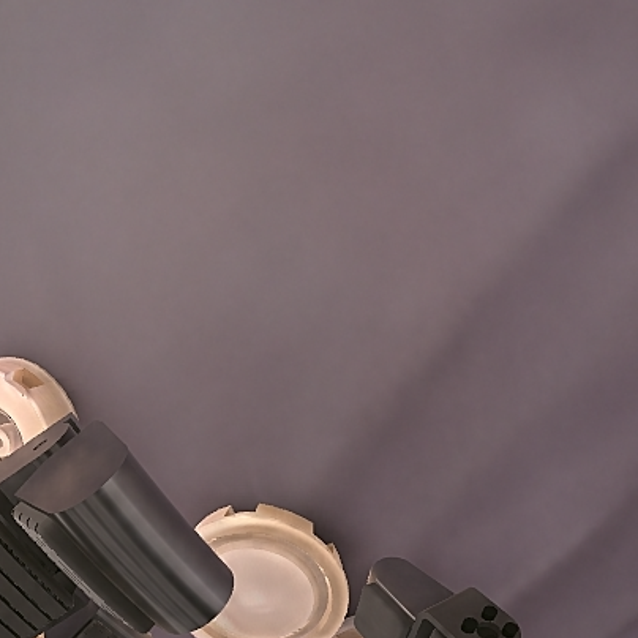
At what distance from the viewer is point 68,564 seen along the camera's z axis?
1.82 inches

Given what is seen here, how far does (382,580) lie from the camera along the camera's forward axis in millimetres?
118

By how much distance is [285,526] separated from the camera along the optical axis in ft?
0.487

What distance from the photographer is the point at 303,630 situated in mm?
153

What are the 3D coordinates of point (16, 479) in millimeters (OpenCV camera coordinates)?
(-46, 25, 62)

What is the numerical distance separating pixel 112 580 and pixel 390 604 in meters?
0.087

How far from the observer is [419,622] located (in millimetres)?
103

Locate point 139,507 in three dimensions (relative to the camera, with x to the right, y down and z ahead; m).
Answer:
(-0.019, 0.021, 0.048)

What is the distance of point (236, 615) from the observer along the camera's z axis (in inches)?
5.95

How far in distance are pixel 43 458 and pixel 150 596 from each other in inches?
1.15

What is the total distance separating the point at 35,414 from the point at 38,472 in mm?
110

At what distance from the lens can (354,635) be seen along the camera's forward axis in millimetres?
161

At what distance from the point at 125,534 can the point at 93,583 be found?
10 millimetres

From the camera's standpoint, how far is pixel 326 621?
0.150m

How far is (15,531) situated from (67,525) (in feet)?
0.085

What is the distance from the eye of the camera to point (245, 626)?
0.496 ft

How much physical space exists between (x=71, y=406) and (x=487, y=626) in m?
0.157

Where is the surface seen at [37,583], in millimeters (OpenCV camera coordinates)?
(-42, 41, 58)
